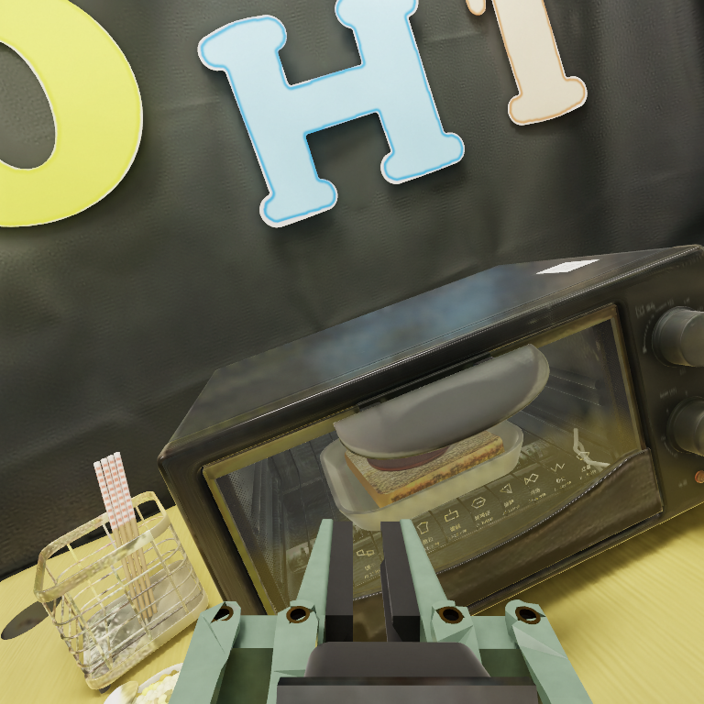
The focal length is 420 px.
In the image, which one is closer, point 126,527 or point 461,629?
point 461,629

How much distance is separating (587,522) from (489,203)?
0.610m

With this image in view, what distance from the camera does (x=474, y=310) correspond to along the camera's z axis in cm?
29.8

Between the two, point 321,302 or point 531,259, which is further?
point 531,259

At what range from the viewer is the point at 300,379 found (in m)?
0.275

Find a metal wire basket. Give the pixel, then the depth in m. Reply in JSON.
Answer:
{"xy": [123, 629], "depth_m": 0.383}

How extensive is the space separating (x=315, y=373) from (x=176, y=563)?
1.061 ft

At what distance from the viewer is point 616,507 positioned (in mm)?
276

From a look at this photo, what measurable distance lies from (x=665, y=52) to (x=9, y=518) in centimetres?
143.2

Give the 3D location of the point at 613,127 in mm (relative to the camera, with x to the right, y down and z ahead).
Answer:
(516, -442, 823)

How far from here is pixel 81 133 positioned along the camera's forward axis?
538 millimetres

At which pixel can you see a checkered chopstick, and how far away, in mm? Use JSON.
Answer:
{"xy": [112, 465], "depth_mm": 436}

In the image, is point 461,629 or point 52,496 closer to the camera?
point 461,629

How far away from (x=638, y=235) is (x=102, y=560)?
1.006m

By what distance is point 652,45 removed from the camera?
85.2 cm

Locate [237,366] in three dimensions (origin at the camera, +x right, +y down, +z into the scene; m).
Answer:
(-0.114, 0.014, 0.418)

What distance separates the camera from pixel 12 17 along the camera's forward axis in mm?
516

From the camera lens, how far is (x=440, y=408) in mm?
208

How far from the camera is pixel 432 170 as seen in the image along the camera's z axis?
69.5cm
